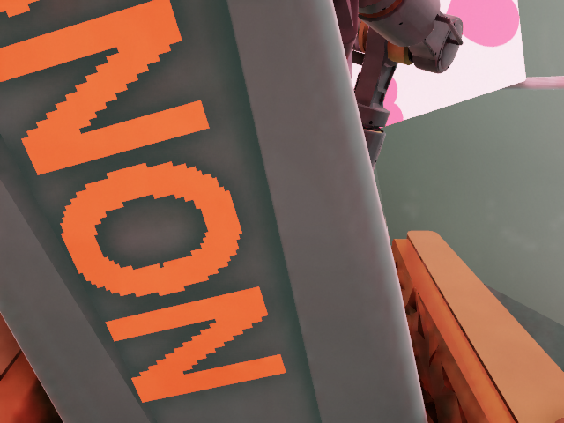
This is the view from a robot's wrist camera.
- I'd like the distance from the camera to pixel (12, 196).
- 3.0 centimetres
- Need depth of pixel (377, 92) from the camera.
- 60.2 centimetres
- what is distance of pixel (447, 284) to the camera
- 5.2 centimetres
